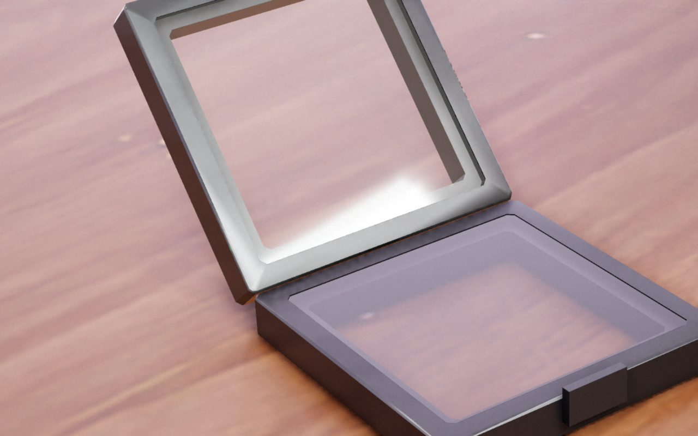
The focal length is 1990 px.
[request] Distance of the surface at [663, 146] from the lens in millimeters? Return JSON.
[reply] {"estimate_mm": 480}
[request] What's the camera depth reading for the surface at [53, 6] in millimeters? Return JSON.
[reply] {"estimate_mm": 581}
[request] Find the depth of the surface at [588, 405]. (Unit: millimeters) Return JSON.
[reply] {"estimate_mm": 373}
